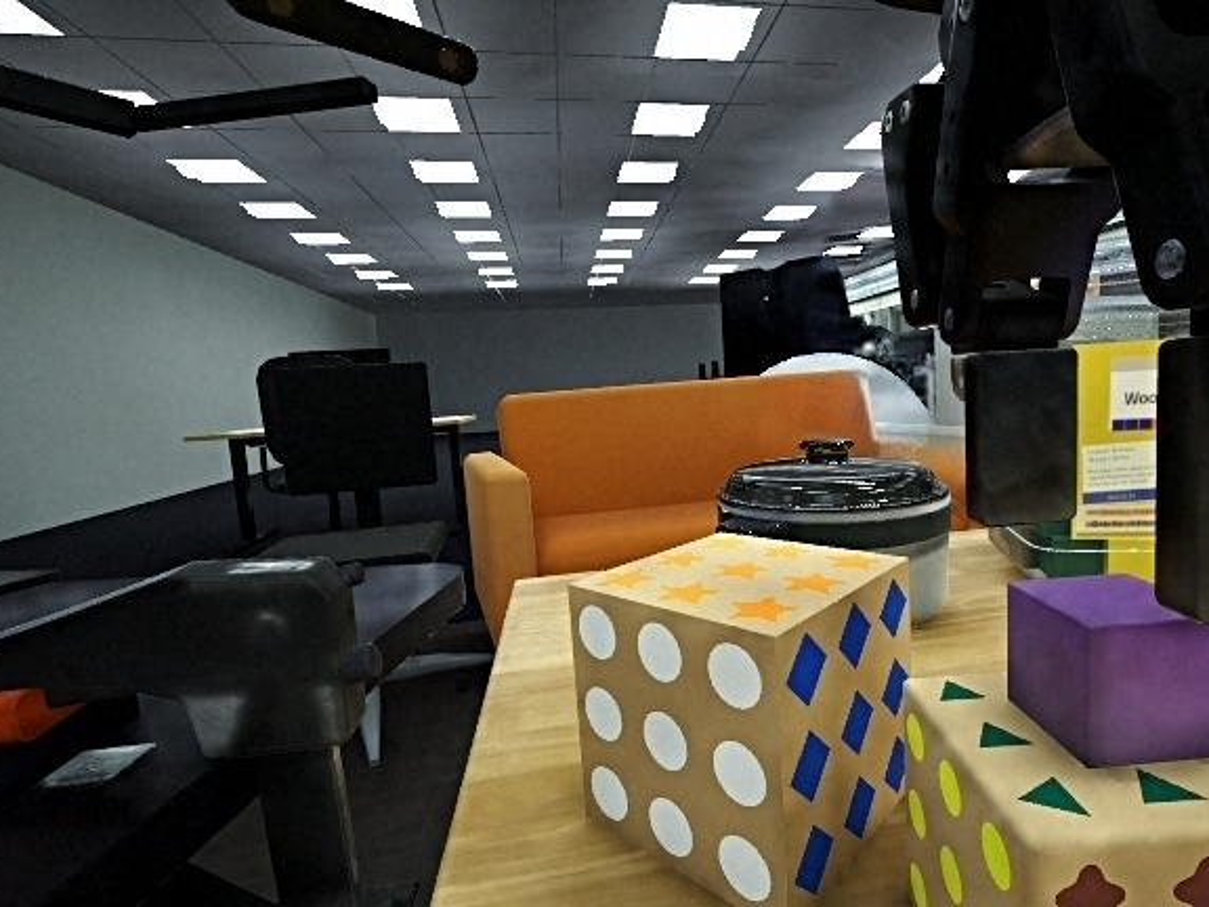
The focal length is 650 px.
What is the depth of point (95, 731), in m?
0.165
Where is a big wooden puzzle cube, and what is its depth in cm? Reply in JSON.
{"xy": [800, 742], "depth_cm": 14.3}
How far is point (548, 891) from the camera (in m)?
0.161
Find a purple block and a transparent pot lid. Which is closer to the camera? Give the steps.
Purple block: pixel (1096, 643), depth ≈ 10.7 cm
Transparent pot lid: pixel (758, 483), depth ≈ 32.4 cm
Comparison: 10.7 < 32.4
Closer to the camera: purple block
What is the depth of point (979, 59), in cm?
11.4
